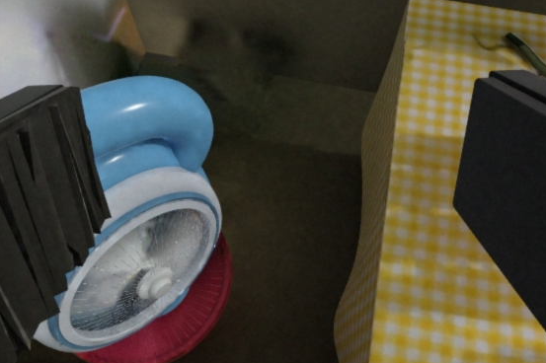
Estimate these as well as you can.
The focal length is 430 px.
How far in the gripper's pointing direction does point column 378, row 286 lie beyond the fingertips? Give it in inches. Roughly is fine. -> approximately 9 in
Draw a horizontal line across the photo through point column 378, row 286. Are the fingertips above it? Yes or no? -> yes
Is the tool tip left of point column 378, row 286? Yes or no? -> yes
